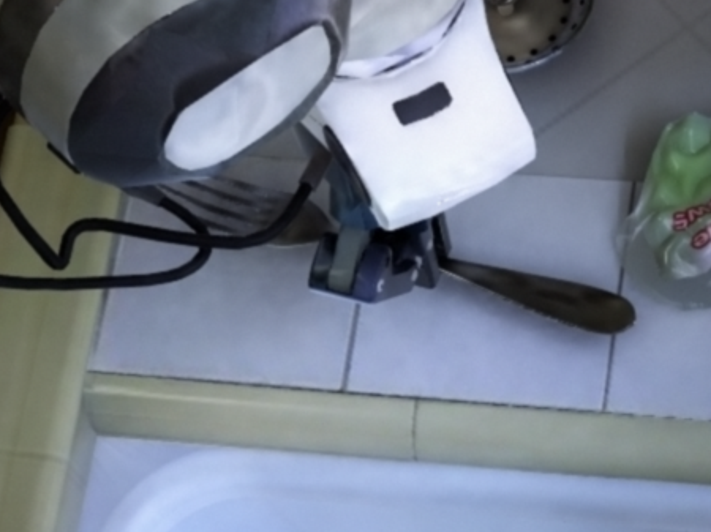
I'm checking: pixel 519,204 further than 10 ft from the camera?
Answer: no
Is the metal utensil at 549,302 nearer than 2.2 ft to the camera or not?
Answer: no
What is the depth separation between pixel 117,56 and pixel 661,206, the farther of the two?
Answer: ~1.0 ft
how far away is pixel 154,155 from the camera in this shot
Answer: ~3.9 ft
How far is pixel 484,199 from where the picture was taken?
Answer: ~5.0 ft
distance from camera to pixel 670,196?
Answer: ~4.9 ft
